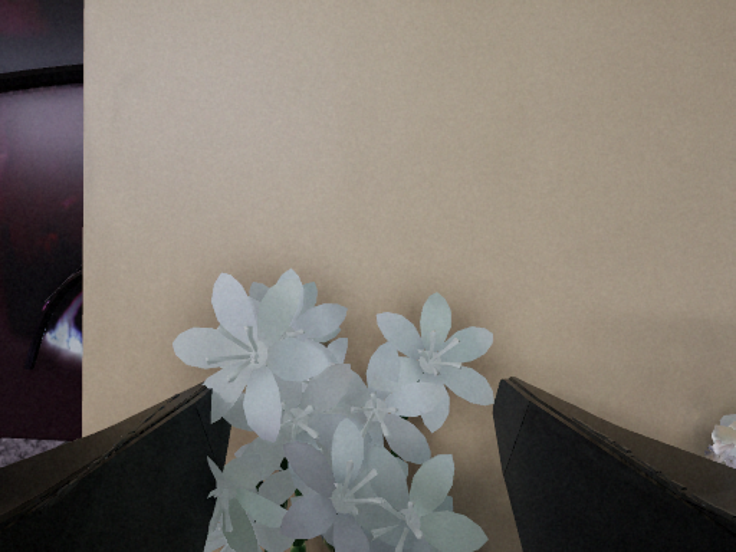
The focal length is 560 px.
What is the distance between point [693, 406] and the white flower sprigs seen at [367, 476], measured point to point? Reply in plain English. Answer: The 3D distance between point [693, 406] and the white flower sprigs seen at [367, 476] comes to 9.1cm.
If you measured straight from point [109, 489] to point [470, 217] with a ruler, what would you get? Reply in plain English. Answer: distance from point [109, 489] to point [470, 217] is roughly 10.0cm
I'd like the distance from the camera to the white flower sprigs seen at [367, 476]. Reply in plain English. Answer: The estimated depth of the white flower sprigs seen at [367, 476] from the camera is 9.8cm.
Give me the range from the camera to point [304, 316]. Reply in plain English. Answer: The range from the camera to point [304, 316] is 11.9cm.
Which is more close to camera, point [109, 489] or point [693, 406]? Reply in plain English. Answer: Weighing point [109, 489] against point [693, 406] for camera distance, the nearer is point [109, 489].
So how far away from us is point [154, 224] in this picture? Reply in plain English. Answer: Judging by eye, point [154, 224] is 13.8cm from the camera.
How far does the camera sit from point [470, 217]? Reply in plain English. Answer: Point [470, 217] sits 13.8cm from the camera.
